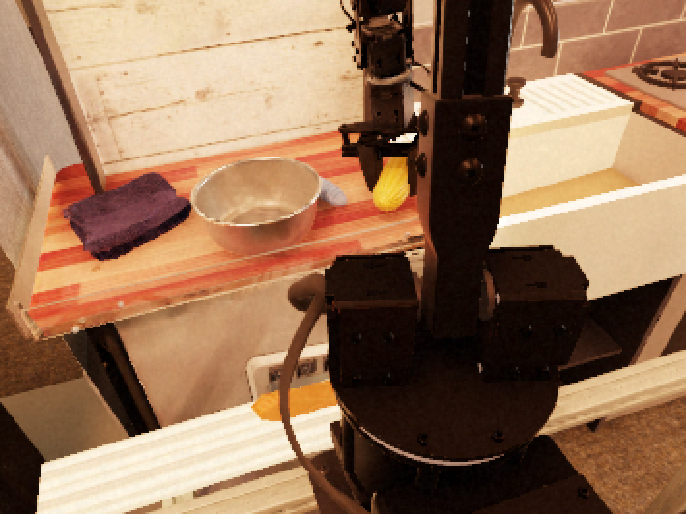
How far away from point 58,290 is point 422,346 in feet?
1.109

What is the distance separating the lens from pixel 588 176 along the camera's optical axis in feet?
2.362

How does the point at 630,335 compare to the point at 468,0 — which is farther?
the point at 630,335

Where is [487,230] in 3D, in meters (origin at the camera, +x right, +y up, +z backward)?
(0.049, 0.008, -0.181)

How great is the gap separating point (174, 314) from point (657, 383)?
36.7 centimetres

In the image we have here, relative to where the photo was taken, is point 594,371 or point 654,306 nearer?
point 654,306

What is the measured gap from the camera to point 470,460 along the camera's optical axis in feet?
0.625

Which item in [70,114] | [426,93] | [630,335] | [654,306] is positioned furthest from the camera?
[630,335]

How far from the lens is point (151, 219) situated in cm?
47.9

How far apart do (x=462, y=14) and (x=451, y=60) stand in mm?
13

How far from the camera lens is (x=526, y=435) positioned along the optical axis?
196 millimetres

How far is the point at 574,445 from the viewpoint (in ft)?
2.871

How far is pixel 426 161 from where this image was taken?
0.179m

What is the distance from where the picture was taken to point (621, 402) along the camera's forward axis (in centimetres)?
35.2

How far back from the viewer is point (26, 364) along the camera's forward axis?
1.033m

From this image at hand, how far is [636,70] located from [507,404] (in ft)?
2.298

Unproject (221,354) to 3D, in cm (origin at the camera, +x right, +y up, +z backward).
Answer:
(-11.9, -9.5, -48.0)
